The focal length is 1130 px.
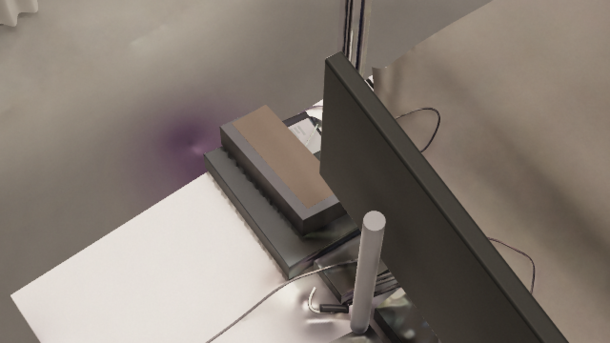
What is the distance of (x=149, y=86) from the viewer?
10.131 ft

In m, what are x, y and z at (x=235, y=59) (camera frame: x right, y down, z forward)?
(-0.192, -0.311, 3.134)

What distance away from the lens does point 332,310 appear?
196.6cm

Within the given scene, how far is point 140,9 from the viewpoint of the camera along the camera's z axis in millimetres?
3217

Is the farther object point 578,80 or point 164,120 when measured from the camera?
point 164,120

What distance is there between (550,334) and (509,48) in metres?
0.996

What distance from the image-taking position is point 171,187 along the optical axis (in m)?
2.934

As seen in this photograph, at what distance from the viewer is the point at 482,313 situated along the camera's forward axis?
150.4 cm

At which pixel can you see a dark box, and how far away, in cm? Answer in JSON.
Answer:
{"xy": [254, 133], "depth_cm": 203.1}

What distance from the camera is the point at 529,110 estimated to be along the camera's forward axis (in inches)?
86.16

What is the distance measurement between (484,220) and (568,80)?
0.364 meters

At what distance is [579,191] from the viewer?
2.098 meters

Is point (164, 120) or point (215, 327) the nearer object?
point (215, 327)

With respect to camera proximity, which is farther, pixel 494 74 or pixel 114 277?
pixel 494 74

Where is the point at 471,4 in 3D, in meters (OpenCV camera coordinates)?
(0.477, -0.479, 3.238)

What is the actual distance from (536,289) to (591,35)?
0.582 metres

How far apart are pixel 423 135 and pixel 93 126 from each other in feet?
3.850

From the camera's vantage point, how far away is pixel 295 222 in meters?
1.986
